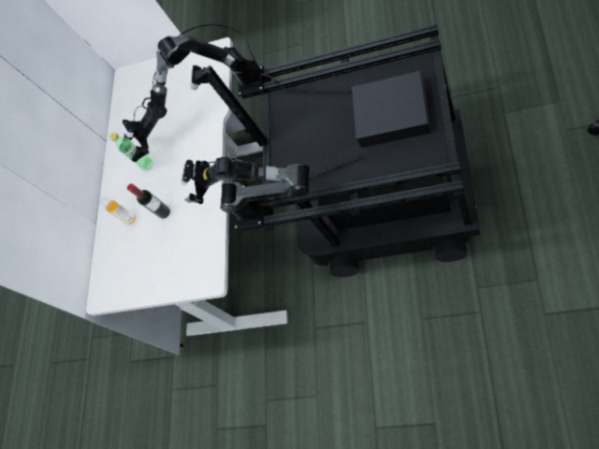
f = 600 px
1. From the camera's point of view, is the orange juice bottle located at (124, 214) more than 19ft away?
nope
2. How far is the spot at (211, 263) from me, looking through this camera? Roughly is fine.
approx. 7ft
3. Range to the green soda bottle located at (130, 147)? Roughly is fine.
approx. 8ft
4. Which one is farther, camera-wise: the wine bottle located at (153, 201) or the spot at (437, 291)?
the spot at (437, 291)
5. Which one is more in the foreground, the spot at (136, 152) or the spot at (501, 109)?
the spot at (136, 152)
6. Find the distance between the spot at (282, 144) and the camera. Roughly is fine.
approx. 8ft
7. Is the spot at (4, 17) less than 3ft out from the lens?
nope
